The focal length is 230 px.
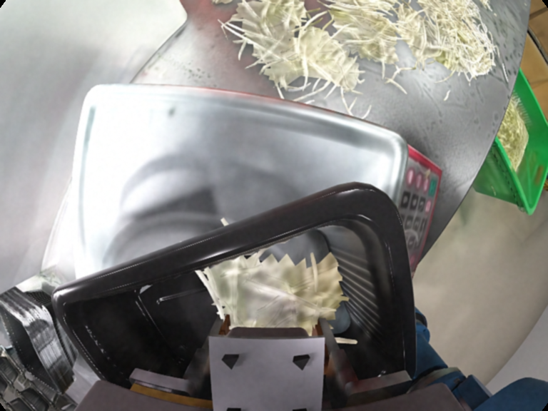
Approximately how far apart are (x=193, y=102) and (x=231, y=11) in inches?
7.36

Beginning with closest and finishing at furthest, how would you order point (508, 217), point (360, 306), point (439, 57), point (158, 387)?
point (158, 387), point (360, 306), point (439, 57), point (508, 217)

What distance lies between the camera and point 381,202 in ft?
0.234

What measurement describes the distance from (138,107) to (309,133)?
102 millimetres

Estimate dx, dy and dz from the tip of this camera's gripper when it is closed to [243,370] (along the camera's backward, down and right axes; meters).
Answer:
(0.089, -0.036, -0.005)

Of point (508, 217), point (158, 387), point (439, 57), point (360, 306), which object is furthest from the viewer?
point (508, 217)

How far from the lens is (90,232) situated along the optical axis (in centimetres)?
12.6

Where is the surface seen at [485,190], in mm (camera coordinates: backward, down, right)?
(-690, -61, 887)

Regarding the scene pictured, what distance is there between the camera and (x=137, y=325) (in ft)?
0.422

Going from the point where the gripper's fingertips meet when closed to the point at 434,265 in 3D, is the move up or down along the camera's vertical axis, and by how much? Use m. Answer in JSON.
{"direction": "down", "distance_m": 0.258}

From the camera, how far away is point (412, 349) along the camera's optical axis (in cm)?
8.2

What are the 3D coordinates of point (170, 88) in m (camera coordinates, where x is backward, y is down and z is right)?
(-0.111, -0.066, -0.058)

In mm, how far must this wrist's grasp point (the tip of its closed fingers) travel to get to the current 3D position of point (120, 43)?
271

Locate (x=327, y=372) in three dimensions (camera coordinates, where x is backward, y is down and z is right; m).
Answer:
(-0.093, 0.084, 0.027)

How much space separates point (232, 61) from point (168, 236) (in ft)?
0.618

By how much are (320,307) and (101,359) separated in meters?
0.139

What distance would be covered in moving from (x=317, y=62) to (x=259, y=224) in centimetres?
20.8

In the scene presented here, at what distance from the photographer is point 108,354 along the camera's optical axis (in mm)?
97

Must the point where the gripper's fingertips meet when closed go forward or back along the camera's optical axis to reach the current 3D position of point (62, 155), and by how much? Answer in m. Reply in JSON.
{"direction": "forward", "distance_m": 0.049}

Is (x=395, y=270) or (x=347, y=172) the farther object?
(x=347, y=172)

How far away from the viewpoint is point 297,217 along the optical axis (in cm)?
7.2

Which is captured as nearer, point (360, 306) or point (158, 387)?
point (158, 387)

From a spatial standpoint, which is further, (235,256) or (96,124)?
(96,124)

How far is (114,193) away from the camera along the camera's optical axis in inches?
4.79

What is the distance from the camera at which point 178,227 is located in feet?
0.421

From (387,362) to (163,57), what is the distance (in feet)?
1.092

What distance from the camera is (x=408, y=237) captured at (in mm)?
175
